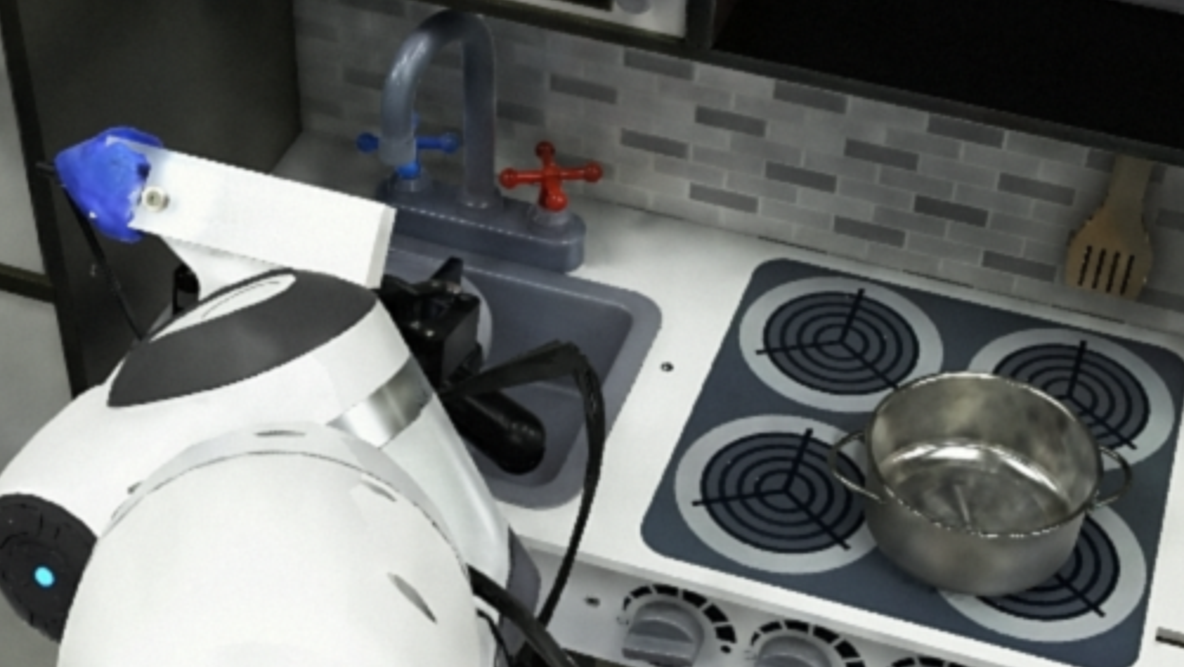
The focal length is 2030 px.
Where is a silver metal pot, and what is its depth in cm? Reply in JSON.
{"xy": [953, 500], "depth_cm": 108.4}
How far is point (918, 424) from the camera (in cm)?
109.2
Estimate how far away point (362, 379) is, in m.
0.767
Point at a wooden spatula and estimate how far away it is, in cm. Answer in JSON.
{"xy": [1130, 235], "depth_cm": 114.3}
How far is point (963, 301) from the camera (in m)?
1.208
